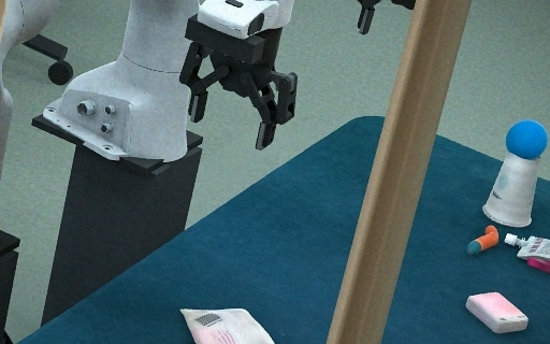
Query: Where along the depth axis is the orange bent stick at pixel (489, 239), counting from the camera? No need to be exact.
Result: 3.1 m
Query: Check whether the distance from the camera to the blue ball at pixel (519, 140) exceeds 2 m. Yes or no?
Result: yes
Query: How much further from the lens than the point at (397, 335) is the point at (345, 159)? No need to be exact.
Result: 0.5 m
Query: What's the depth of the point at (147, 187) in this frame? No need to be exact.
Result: 3.1 m
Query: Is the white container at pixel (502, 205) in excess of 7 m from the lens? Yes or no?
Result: no
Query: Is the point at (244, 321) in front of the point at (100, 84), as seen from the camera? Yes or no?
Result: yes
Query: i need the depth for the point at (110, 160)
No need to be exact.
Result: 3.1 m
